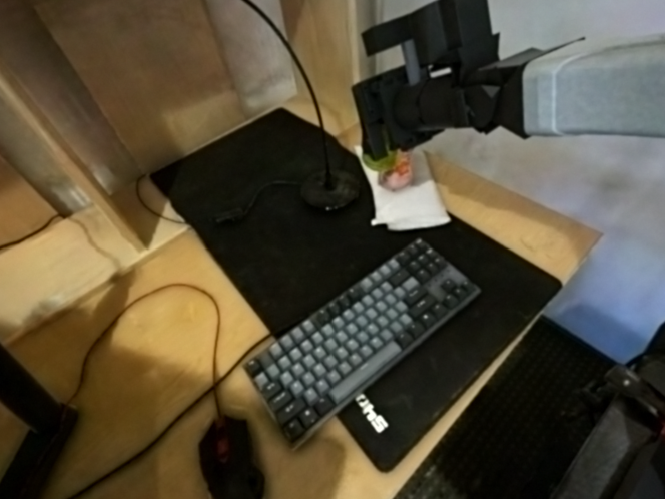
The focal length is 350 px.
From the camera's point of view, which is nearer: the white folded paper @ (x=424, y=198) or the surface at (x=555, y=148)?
the white folded paper @ (x=424, y=198)
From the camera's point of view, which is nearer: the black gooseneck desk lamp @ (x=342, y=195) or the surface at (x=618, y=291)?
the black gooseneck desk lamp @ (x=342, y=195)
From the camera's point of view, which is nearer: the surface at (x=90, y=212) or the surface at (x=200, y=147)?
the surface at (x=90, y=212)
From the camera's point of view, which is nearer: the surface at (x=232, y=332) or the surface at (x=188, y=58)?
the surface at (x=232, y=332)
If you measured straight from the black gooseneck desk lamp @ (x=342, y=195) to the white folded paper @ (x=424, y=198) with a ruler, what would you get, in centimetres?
16.5 cm
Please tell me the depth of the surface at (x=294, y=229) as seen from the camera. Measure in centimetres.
69.8 cm
